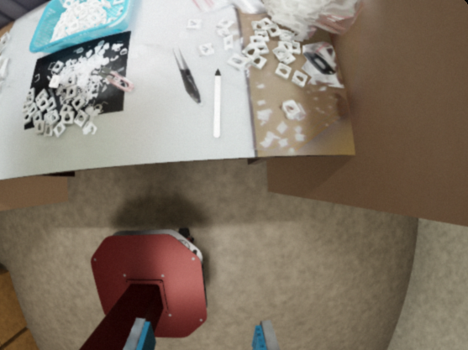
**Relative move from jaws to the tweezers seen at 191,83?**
Go 1.4 inches to the left, 8.4 inches up and 13.2 inches forward.

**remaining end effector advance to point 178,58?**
13.8 inches forward.

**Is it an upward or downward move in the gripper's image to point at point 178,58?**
Looks like up.

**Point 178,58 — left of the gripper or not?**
yep

